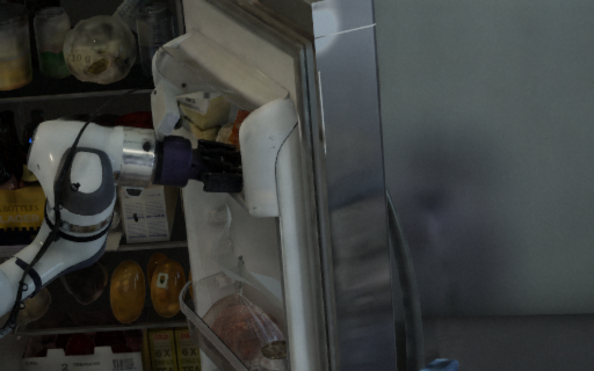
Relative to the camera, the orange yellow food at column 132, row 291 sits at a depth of 10 feet.
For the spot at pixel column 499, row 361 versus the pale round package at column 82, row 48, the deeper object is the spot at pixel column 499, row 361.
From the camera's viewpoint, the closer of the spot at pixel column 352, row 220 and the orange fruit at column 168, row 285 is the spot at pixel column 352, row 220.
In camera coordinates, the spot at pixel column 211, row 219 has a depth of 9 feet.
